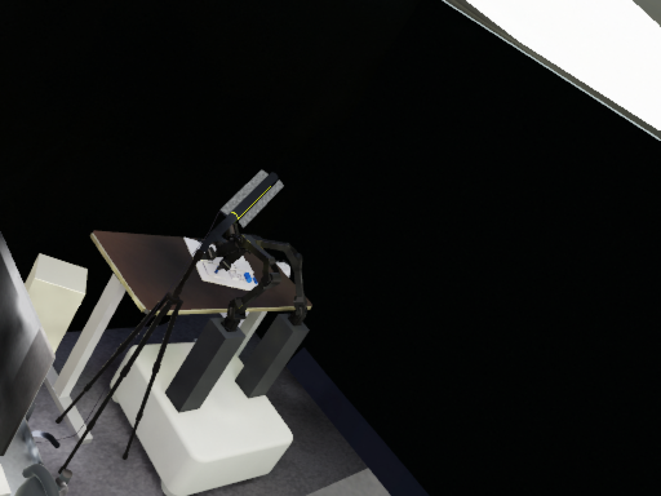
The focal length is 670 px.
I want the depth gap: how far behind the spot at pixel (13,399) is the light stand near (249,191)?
1.15 m
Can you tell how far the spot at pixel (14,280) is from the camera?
2.05 m
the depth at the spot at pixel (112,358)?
3.11 m
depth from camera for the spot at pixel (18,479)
1.99 m
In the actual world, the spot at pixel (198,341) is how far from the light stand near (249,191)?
0.78 m
